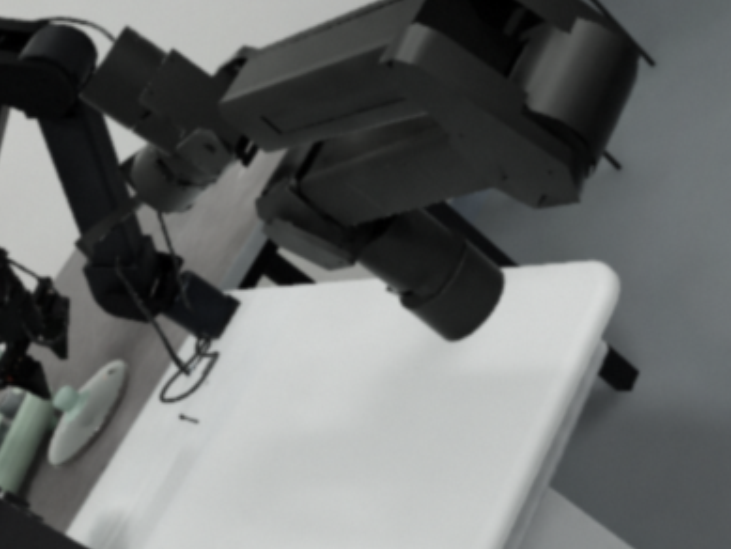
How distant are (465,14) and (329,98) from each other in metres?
0.10

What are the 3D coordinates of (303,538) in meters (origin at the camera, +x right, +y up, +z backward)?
(-0.045, -0.193, -0.780)

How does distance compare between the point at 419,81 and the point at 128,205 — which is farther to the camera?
the point at 128,205

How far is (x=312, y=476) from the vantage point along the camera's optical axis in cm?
82.5

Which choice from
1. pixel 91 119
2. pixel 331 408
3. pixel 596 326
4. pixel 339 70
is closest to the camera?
pixel 339 70

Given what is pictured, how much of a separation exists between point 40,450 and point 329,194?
919 mm

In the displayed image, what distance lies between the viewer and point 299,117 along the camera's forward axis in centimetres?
60.8

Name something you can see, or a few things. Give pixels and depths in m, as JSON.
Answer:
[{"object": "clear lid", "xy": [66, 448], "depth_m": 1.323}]

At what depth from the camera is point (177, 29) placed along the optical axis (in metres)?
2.15

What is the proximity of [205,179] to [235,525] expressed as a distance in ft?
0.98

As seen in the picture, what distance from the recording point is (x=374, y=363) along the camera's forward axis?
85.7 cm

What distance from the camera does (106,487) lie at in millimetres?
1185

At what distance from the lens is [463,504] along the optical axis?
2.138 ft

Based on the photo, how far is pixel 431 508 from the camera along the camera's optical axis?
67.6cm

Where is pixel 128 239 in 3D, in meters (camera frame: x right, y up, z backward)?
(-0.250, 0.037, -1.128)

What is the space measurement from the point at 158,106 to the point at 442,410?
0.28 meters

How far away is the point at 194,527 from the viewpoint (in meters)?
0.94

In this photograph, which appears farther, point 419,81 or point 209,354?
point 209,354
